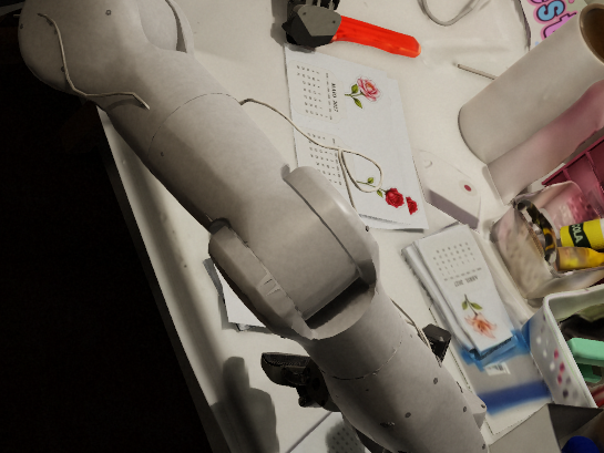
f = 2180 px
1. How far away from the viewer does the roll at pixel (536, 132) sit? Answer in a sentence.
I'd estimate 2.54 m.
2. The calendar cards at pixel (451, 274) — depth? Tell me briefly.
Roughly 2.44 m from the viewpoint.
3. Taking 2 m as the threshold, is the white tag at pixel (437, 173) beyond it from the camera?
Yes
